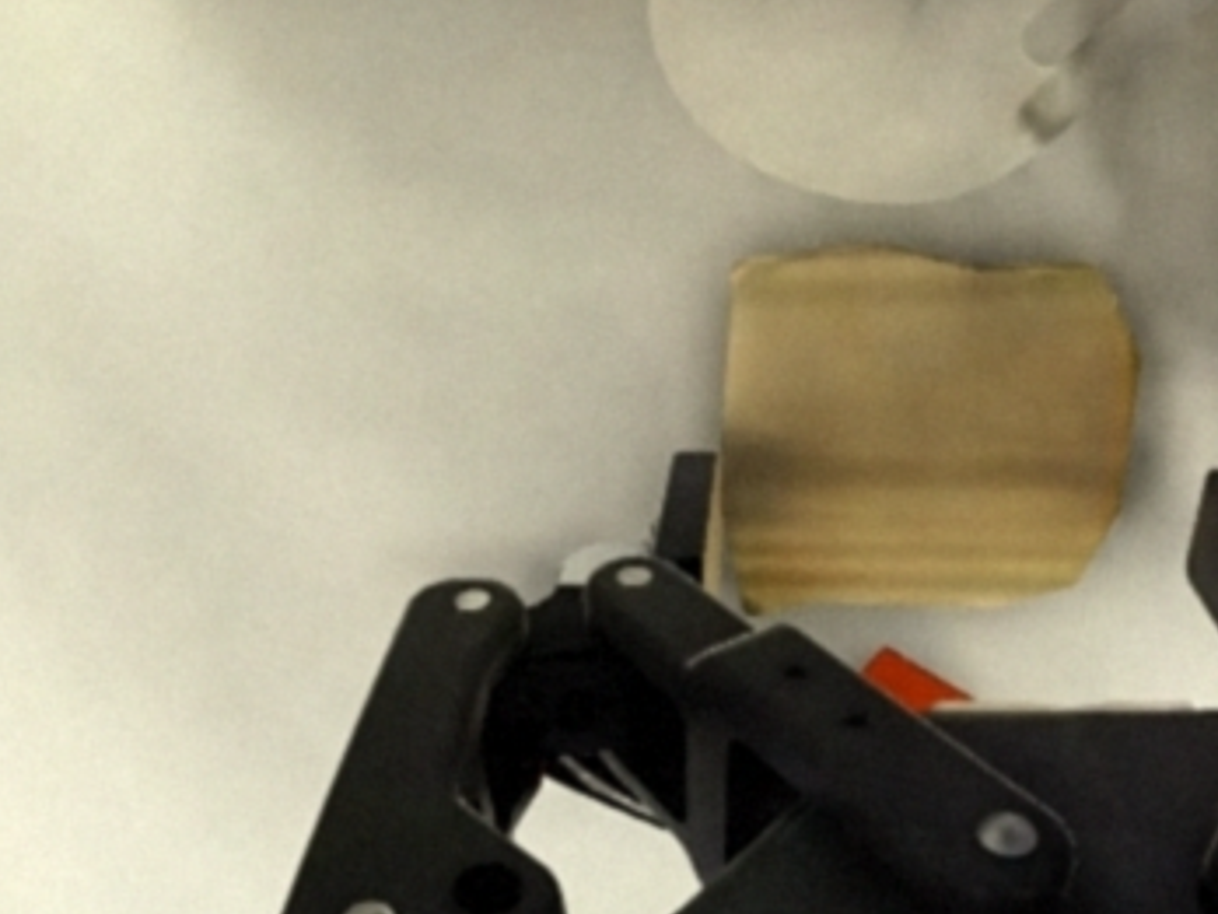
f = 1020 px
### Before the grasp: does the beige striped slab fit within a 5.7 in grip aperture?
yes

